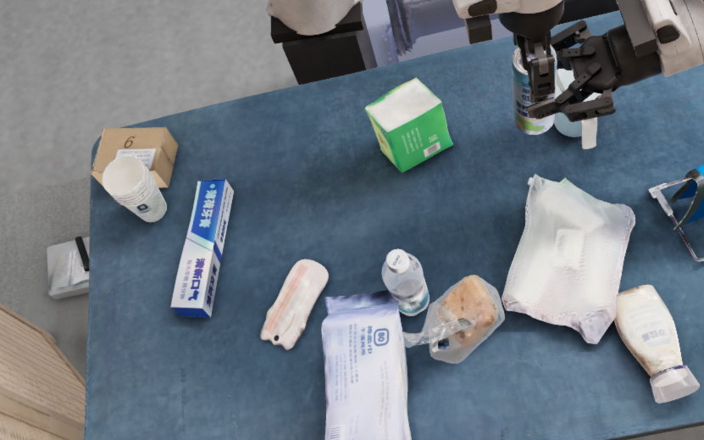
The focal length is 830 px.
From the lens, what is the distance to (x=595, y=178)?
1306 millimetres

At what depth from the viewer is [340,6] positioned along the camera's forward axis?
1.502m

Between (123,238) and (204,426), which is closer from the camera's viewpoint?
(204,426)

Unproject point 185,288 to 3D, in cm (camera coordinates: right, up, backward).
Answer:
(-26.5, -10.9, -131.5)

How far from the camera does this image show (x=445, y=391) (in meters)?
1.204

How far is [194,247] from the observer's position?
134.5cm

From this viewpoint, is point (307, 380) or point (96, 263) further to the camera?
point (96, 263)

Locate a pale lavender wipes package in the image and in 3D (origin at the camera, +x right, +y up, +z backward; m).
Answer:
(370,420), at (0.025, -0.265, -1.100)

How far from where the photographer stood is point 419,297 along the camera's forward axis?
1.205 meters

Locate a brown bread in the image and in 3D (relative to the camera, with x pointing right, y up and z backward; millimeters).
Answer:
(446, 339), at (132, -166, -1149)

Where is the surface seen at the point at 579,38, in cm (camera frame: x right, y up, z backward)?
(29.7, 23.7, -108.6)

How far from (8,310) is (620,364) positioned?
4.912ft

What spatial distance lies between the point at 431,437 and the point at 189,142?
68.0 cm

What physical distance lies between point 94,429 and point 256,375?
26.6cm

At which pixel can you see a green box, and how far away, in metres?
(419, 133), 1.307 metres

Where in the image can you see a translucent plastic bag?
[568,283]

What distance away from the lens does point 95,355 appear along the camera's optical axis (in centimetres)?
134.0

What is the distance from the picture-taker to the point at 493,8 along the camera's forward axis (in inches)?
35.11

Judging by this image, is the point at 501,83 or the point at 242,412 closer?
the point at 242,412

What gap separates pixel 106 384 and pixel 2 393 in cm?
24.5

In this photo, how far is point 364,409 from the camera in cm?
111.0
